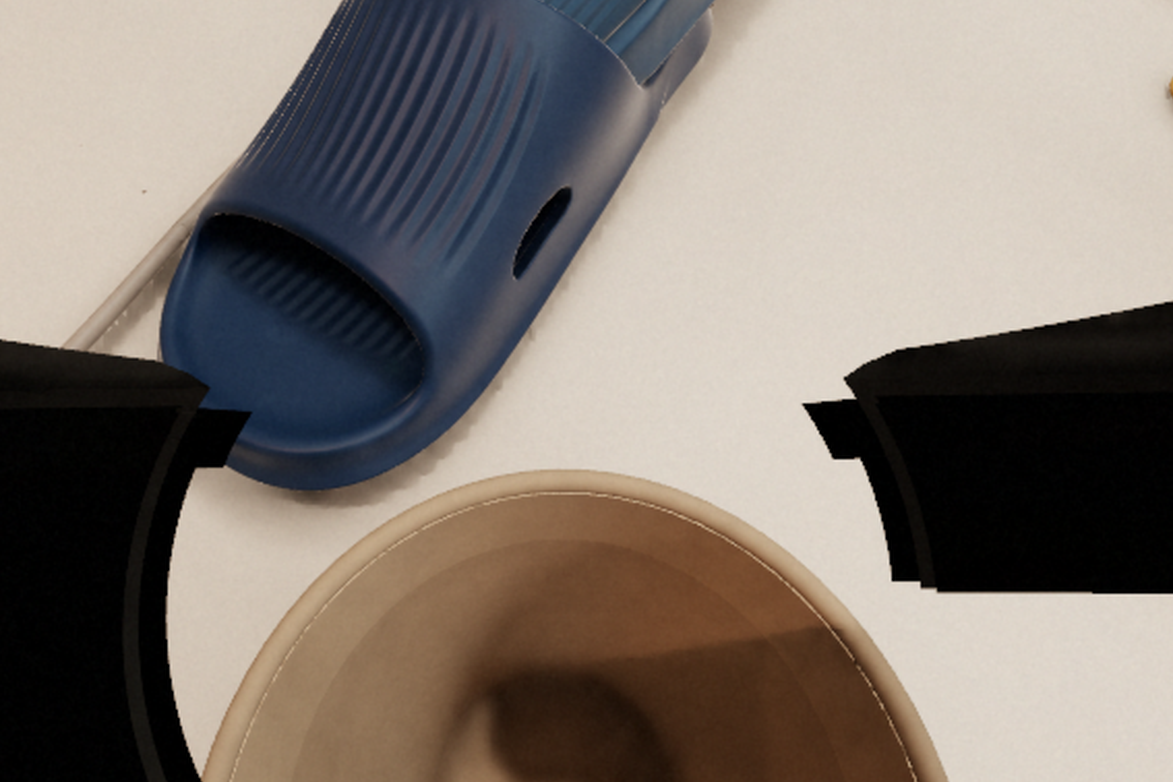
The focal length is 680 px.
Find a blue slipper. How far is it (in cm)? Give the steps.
Position in the image: (532, 116)
Endpoints: (233, 469), (541, 0)
Span in pixels = sqrt((541 - 233)**2 + (469 - 0)**2) = 561 px
Actual span ~ 14.9 cm
Depth = focal length * actual span / span in pixels = 680 * 14.9 / 561 = 18.1 cm
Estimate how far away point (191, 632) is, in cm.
18.0
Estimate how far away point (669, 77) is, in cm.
26.3
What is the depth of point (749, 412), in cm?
21.0
